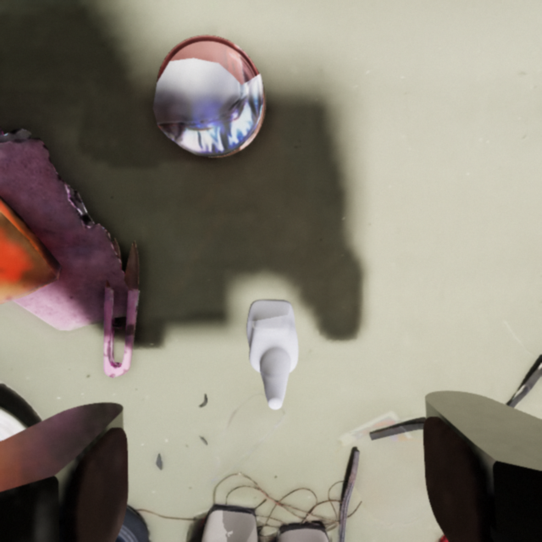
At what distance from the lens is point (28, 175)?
190 millimetres

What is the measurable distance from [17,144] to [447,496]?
0.250 metres

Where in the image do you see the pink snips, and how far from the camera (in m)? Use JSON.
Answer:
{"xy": [109, 363], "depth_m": 0.234}

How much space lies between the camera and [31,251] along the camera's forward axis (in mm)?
199

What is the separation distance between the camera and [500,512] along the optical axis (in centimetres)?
6.9

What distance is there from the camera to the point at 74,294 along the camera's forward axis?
22.6 cm

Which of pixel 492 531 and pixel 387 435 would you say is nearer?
pixel 492 531

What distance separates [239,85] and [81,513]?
7.57 inches

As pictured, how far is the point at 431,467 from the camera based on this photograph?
0.318 ft

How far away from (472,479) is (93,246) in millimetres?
224

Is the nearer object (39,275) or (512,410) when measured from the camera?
(512,410)

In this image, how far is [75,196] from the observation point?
20.5 centimetres

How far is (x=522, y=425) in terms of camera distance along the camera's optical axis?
0.085 m

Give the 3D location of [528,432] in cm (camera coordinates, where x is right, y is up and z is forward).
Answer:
(6.4, -4.0, 8.2)

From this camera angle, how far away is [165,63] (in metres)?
0.179

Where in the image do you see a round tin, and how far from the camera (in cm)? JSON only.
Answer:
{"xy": [201, 71], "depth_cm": 18.0}

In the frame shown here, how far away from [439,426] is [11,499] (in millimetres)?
101

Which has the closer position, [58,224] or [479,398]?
[479,398]

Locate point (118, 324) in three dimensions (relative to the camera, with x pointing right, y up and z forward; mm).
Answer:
(-106, -38, 230)
